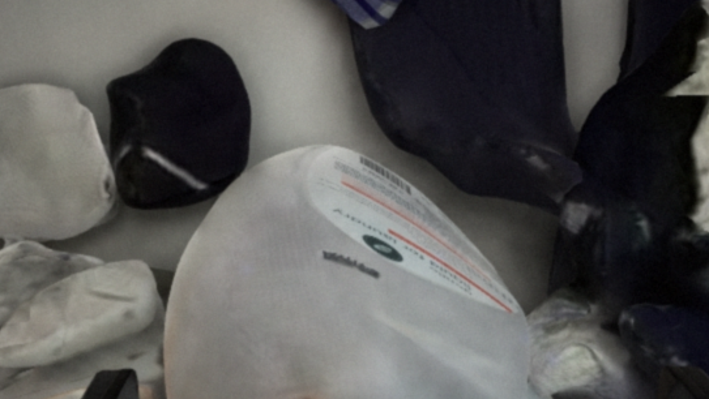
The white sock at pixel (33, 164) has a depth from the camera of 46 centimeters.
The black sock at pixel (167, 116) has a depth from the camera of 45 centimeters.
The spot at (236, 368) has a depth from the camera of 29 centimeters.
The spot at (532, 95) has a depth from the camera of 45 centimeters.
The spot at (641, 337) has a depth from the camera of 39 centimeters.
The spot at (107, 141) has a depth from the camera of 49 centimeters.
